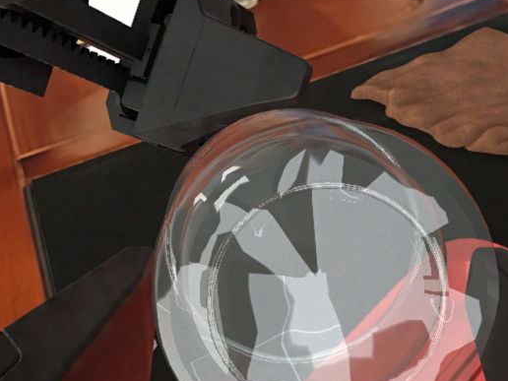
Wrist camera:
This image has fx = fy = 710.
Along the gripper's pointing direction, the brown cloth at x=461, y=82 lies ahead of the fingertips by 0.383 m.
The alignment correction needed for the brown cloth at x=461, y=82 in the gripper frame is 0.141 m right and 0.066 m down.
